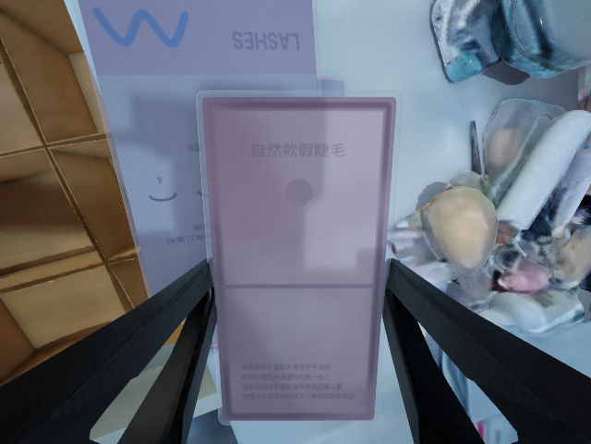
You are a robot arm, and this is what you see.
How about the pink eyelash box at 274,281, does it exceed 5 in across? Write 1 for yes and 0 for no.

0

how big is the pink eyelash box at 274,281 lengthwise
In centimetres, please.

13.9 cm

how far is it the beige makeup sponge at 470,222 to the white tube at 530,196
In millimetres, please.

67 mm

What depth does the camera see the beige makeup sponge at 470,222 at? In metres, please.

0.144 m

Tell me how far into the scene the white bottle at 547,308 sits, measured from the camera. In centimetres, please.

18.2 cm

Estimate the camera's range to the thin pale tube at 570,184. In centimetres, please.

16.7 cm

